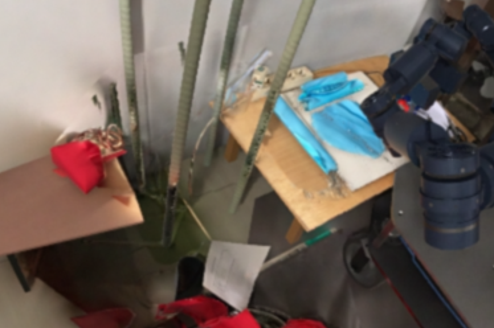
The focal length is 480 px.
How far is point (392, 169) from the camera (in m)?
1.378
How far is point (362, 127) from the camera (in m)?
1.426
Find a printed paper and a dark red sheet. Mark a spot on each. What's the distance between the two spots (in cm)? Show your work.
Printed paper: at (233, 259), depth ~ 133.0 cm
Dark red sheet: at (107, 326), depth ~ 110.7 cm
Gap across the image ~ 33.2 cm
Depth gap = 133.0 - 110.7 = 22.3 cm
Total distance = sqrt(gap across the image**2 + depth gap**2) = sqrt(33.2**2 + 22.3**2) = 40.0 cm
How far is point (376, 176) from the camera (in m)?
1.344
